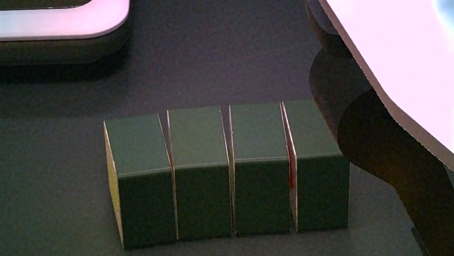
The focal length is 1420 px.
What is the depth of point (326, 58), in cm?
27.4
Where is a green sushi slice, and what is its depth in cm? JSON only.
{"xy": [258, 166], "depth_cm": 54.0}
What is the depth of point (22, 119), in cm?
62.4
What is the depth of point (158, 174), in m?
0.54
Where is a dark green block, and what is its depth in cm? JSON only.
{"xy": [153, 192], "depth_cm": 54.1}
